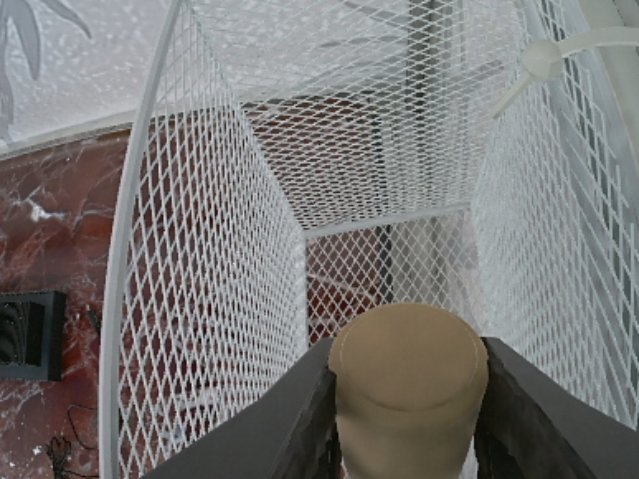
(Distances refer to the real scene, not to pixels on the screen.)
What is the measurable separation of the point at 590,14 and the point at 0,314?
0.566m

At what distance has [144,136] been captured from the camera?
91mm

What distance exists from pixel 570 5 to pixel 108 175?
1.816 ft

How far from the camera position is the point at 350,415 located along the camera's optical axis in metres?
0.069

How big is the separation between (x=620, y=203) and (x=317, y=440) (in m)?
0.068

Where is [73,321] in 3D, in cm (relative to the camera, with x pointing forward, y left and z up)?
(48.3, 28.3, -8.4)

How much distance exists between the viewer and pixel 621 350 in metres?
0.076

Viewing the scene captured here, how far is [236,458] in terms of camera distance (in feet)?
0.148

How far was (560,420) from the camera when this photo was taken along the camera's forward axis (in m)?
0.048

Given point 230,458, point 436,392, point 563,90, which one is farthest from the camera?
point 563,90

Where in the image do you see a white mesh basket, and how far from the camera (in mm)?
(534,68), 76 mm

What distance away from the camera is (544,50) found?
0.242 ft

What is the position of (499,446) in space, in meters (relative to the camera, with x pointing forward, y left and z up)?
(0.074, -0.032, -0.037)

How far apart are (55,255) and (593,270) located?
57.4 cm

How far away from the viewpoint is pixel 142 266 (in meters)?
0.491

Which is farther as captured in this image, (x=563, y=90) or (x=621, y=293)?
(x=563, y=90)

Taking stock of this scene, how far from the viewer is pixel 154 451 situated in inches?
16.58
